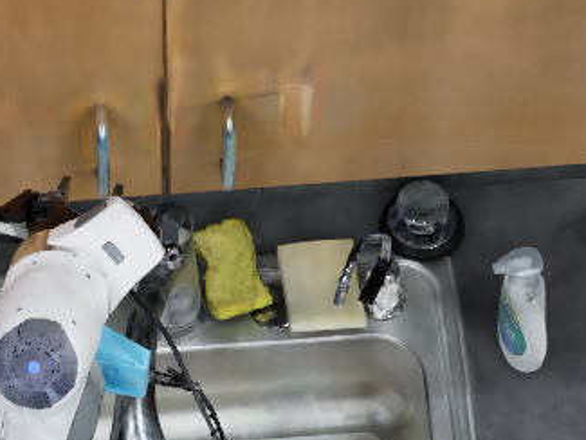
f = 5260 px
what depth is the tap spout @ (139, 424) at 4.78m
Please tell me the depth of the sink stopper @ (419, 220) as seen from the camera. 5.08m
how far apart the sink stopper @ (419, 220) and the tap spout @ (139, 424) 0.44m
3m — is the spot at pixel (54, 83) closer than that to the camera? no
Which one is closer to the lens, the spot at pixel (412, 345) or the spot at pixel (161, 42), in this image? the spot at pixel (161, 42)
